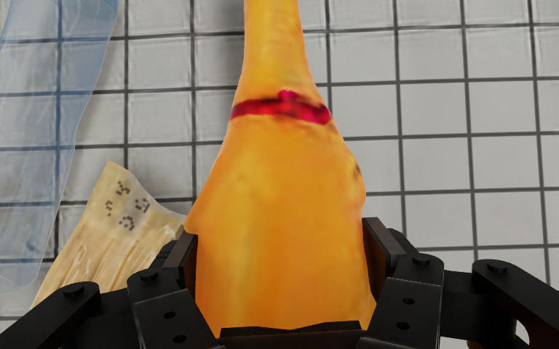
the spot at pixel (446, 179) depth estimate: 264 mm
depth reading for the spot at pixel (129, 305): 104 mm
distance camera to the spot at pixel (448, 326): 105 mm
farther item, the spot at pixel (470, 132) vs the spot at pixel (400, 299): the spot at pixel (470, 132)
depth reading for the spot at pixel (415, 222): 263 mm
